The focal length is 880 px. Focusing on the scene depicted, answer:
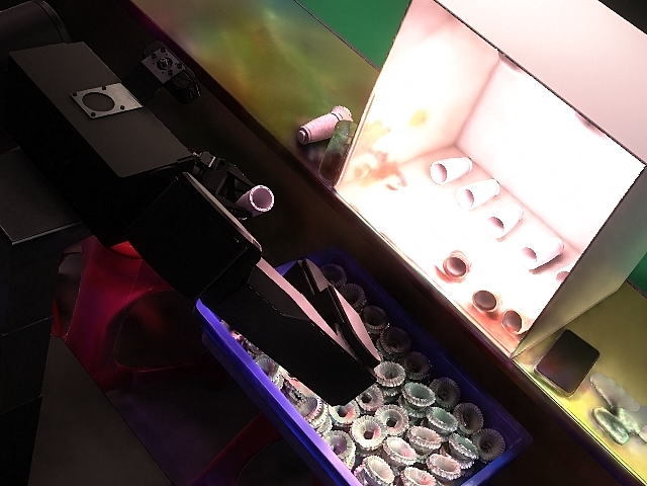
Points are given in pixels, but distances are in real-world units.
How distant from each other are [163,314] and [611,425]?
1.236m

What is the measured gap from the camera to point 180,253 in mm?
1014

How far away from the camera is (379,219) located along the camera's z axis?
1720 millimetres

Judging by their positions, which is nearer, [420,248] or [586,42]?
[586,42]

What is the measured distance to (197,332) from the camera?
232.6 cm

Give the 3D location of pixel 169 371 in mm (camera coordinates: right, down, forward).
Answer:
(-362, 301, 2080)

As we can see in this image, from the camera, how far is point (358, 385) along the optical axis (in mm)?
1301

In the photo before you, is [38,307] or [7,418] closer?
[38,307]

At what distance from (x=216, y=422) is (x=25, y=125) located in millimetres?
1160

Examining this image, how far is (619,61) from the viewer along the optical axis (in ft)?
4.902

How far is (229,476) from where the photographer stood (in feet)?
6.172

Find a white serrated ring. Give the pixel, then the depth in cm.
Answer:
(365, 443), 160.1 cm

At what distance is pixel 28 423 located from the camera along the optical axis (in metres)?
1.380

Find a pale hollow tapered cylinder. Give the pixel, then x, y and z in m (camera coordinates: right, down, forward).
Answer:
[528,255], at (0.409, 0.025, 1.767)

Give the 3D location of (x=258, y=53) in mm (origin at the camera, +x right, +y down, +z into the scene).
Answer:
(-151, -438, 2046)

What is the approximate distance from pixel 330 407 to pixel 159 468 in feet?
1.187

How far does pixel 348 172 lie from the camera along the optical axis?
5.723 ft

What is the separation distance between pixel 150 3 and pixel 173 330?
0.822 m

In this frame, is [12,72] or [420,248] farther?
[420,248]
